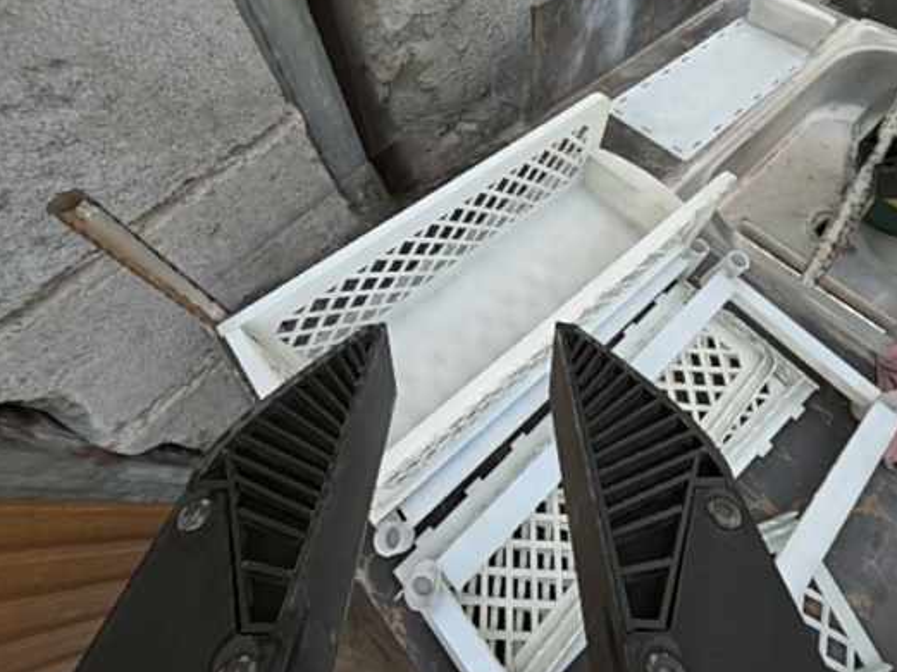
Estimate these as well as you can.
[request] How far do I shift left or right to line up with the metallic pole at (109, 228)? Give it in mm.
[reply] 171mm to the left
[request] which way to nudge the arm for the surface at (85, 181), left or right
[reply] left
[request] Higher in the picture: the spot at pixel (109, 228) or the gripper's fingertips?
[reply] the spot at pixel (109, 228)
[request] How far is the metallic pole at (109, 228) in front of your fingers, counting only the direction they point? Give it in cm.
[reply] 9.0cm
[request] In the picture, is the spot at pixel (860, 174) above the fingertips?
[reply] yes
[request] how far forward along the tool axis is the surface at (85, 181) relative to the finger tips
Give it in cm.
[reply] 22.0cm
